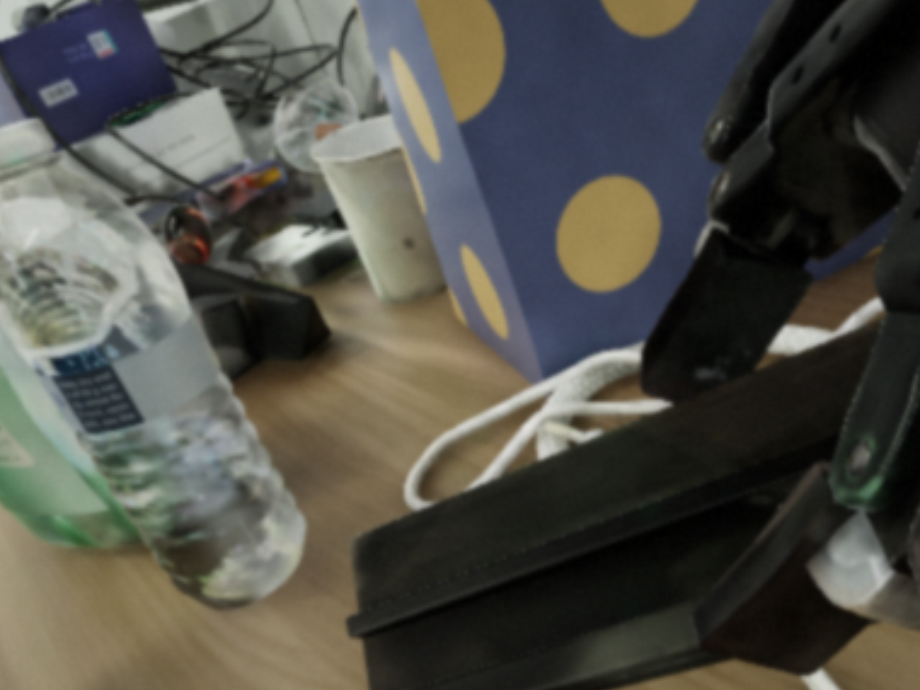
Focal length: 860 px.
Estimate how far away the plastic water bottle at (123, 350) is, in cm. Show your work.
True size ≈ 18.1 cm
Edges: (11, 179), (279, 585)
Size in the image = √((279 − 11)² + (585 − 179)²) = 486 px
Distance = focal length × true size / size in the image = 860 × 18.1 / 486 = 32.0 cm
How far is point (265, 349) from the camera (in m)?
0.61
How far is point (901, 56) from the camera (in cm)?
12.5
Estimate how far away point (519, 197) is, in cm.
37.6
